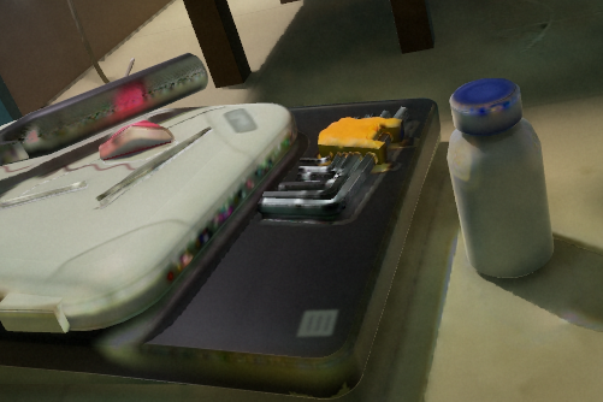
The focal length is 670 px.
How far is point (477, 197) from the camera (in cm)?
31.1
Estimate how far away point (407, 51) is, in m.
0.648
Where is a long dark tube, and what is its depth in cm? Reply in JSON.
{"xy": [173, 74], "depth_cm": 44.2}
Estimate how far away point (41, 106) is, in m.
0.775
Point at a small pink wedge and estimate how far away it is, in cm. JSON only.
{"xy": [118, 147], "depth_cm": 40.0}
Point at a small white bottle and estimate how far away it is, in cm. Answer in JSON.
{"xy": [483, 199], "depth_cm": 30.9}
